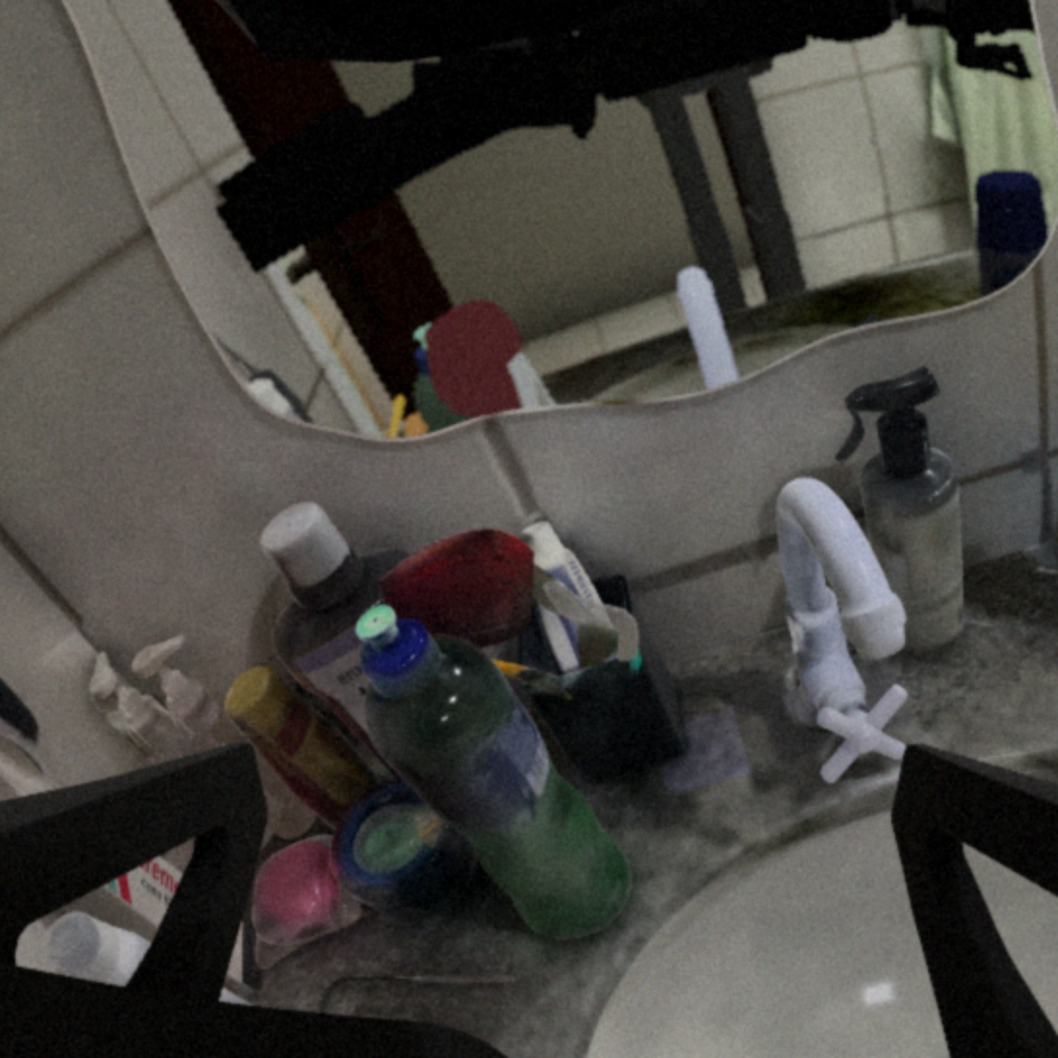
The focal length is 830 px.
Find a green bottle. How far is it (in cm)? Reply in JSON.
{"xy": [485, 727], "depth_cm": 30.8}
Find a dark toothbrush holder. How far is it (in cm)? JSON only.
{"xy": [634, 723], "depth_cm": 44.3}
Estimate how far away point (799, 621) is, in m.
0.397
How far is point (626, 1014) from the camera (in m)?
0.402
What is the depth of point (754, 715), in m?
0.473
